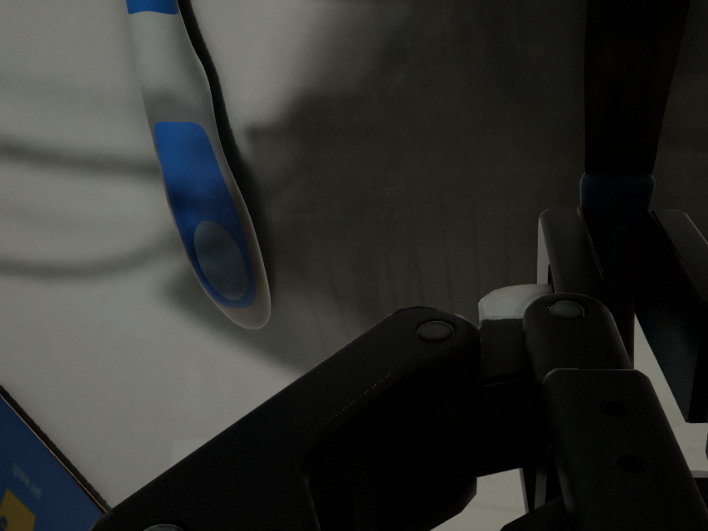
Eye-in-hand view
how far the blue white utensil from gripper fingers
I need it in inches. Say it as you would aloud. three inches
